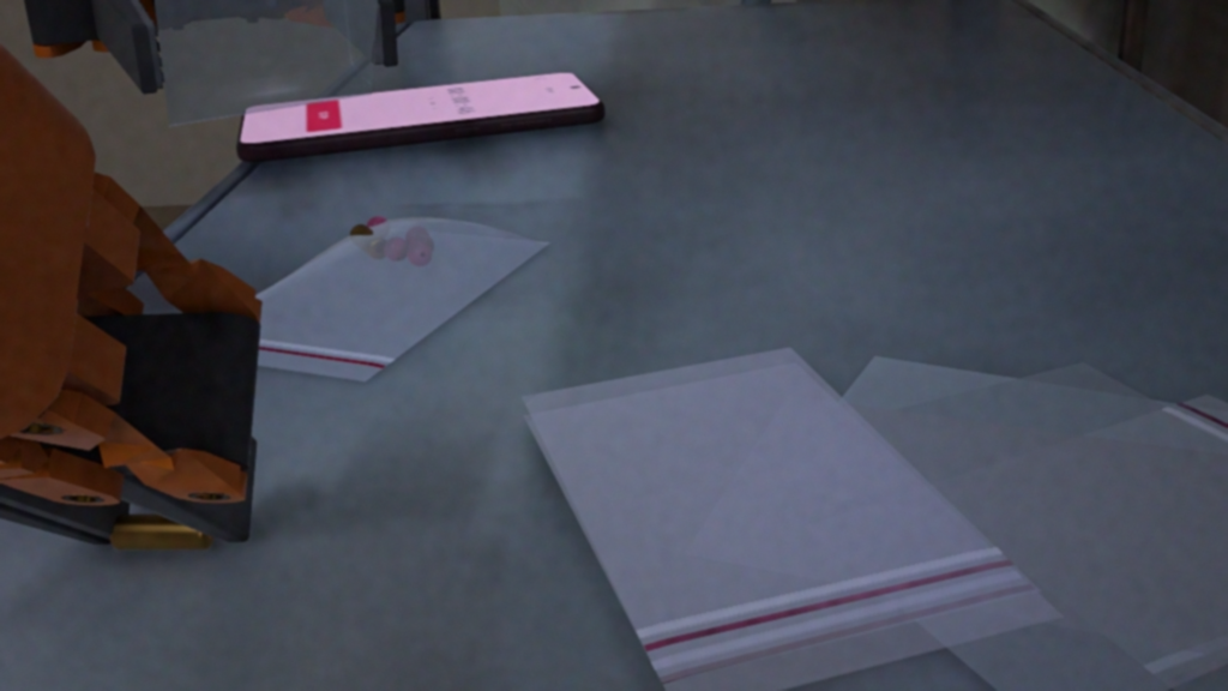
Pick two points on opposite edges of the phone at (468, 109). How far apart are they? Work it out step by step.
True span ~ 15.6 cm
Opposite edges: (237, 136), (596, 95)
Span in pixels = sqrt((596 - 237)**2 + (136 - 95)**2) = 361 px
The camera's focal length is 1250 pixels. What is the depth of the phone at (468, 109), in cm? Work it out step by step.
Depth = focal length * true span / span in pixels = 1250 * 15.6 / 361 = 54.0 cm
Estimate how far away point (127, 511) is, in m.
0.255
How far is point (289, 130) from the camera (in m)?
0.533
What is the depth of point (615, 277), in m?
0.377
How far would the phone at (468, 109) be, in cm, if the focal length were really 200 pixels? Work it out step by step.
Depth = focal length * true span / span in pixels = 200 * 15.6 / 361 = 8.6 cm
